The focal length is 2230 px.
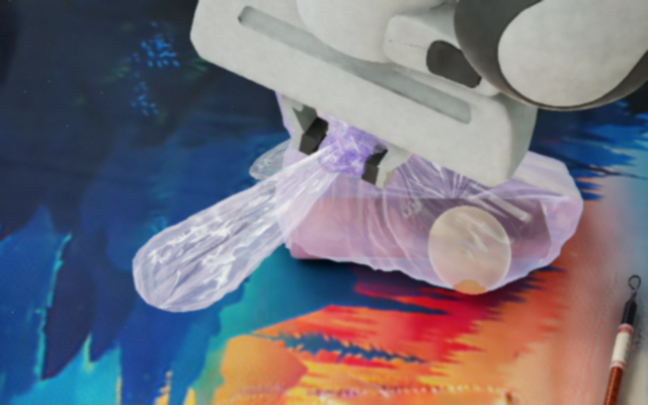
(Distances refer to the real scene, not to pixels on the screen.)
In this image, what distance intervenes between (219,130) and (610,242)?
269 millimetres

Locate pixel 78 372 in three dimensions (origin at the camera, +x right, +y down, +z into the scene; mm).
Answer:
(-146, 101, 1330)

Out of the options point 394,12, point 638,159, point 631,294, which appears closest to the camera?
point 394,12

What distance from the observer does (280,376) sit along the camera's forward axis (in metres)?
1.350

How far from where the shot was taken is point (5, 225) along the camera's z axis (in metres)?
1.402

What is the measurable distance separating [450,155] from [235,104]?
30.2 centimetres

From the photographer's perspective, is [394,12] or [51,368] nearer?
[394,12]

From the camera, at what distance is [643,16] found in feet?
3.418

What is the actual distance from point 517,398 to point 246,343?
0.169 metres

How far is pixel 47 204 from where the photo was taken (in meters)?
1.419

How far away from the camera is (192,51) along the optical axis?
1.535 meters

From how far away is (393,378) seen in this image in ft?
4.467

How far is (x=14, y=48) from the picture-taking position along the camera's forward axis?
4.960ft

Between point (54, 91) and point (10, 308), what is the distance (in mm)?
192

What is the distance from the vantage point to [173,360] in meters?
1.346

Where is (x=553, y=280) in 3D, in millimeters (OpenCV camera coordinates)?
(147, 50, 1435)

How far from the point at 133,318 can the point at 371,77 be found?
0.793 feet

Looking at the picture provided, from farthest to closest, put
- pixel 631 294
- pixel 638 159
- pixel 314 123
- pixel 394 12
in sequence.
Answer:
pixel 638 159 > pixel 631 294 > pixel 314 123 > pixel 394 12

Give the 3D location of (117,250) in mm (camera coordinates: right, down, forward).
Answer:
(-129, 30, 1401)

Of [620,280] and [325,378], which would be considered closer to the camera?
[325,378]

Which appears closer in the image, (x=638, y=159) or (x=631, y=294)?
(x=631, y=294)

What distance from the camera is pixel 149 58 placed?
1524 millimetres

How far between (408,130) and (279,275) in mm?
204
